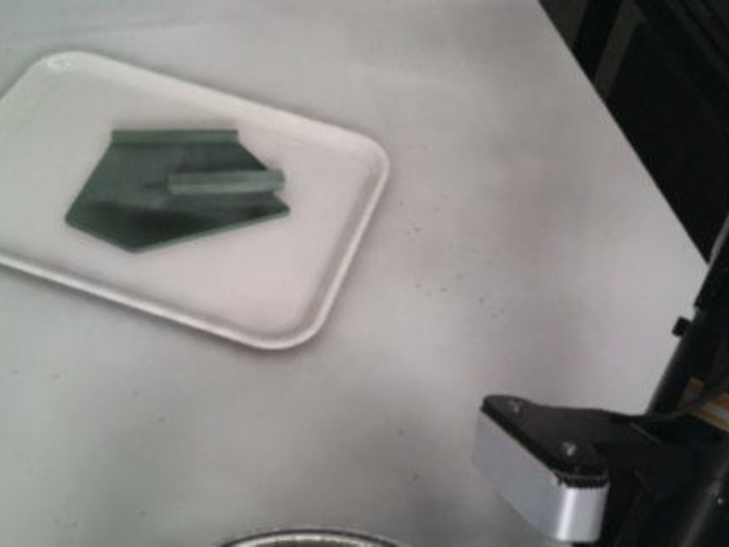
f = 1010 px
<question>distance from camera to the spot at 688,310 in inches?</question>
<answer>about 25.2 in</answer>
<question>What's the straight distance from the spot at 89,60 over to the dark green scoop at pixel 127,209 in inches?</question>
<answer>about 5.8 in</answer>
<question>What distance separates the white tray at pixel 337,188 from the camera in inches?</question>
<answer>about 26.3 in</answer>
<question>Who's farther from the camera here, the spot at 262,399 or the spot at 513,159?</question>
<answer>the spot at 513,159</answer>
